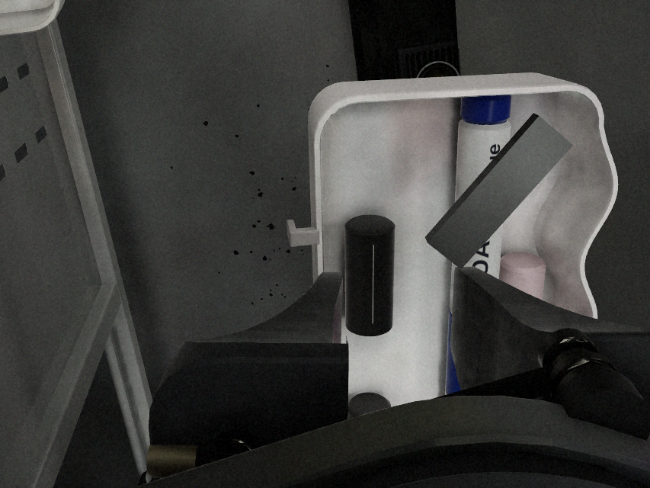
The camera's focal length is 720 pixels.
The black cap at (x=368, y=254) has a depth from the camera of two hundred nineteen millimetres.
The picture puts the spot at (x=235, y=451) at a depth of eighty-three millimetres.
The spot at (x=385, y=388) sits two hundred fifty-nine millimetres from the camera.
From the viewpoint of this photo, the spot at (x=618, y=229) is five hundred fifty millimetres away.
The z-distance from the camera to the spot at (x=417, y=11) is eight hundred sixteen millimetres.
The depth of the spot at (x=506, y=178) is one hundred thirty-one millimetres.
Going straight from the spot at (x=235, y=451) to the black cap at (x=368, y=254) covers one hundred thirty-nine millimetres.
